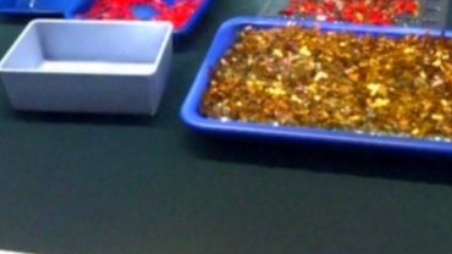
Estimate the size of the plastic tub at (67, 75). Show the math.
Real size ≈ 20.3 cm
Opposite edges: (0, 63), (171, 68)
Size in the image = √((171 - 0)² + (68 - 63)²) = 171 px
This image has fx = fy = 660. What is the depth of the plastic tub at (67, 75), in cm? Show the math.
Distance = focal length × real size / size in the image = 660 × 20.3 / 171 = 78.4 cm
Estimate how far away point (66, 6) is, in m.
1.03
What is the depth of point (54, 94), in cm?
78.7
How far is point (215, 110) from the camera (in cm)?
74.0
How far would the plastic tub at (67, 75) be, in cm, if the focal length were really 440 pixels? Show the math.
Distance = focal length × real size / size in the image = 440 × 20.3 / 171 = 52.2 cm
